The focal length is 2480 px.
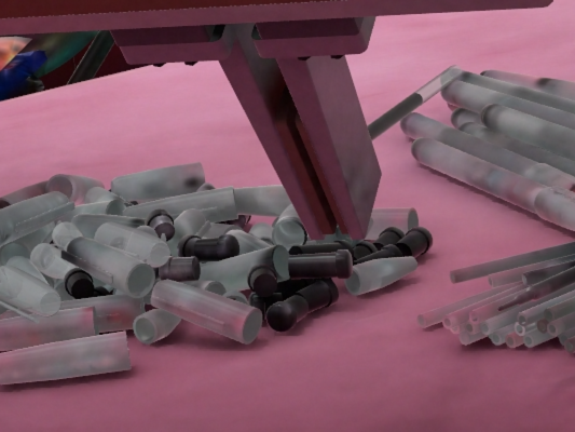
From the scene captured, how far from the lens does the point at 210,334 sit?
71.5 cm

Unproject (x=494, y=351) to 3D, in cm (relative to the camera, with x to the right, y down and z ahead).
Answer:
(5.6, 3.7, 66.9)

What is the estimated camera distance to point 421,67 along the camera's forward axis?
1.07m

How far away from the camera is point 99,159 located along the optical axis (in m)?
0.96

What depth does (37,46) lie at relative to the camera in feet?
7.80

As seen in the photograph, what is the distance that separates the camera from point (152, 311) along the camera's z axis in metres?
0.71

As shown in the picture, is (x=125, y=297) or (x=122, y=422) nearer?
(x=122, y=422)

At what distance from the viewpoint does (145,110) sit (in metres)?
1.04

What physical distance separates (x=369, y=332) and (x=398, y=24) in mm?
494

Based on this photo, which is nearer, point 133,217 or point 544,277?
point 544,277

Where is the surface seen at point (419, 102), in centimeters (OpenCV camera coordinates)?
(3.6, -3.1, 68.0)

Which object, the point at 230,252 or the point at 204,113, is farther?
the point at 204,113

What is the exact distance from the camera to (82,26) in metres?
0.56

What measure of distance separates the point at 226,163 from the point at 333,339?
241 millimetres

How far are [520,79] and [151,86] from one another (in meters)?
0.22

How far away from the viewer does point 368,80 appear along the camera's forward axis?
41.42 inches

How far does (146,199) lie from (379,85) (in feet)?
0.74
